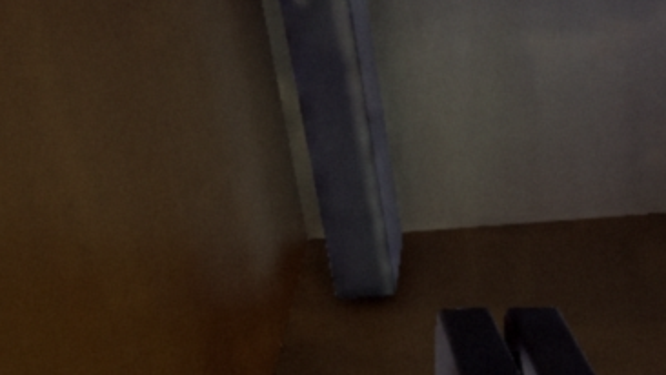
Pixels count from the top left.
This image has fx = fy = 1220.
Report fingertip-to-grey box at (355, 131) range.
About 24 cm
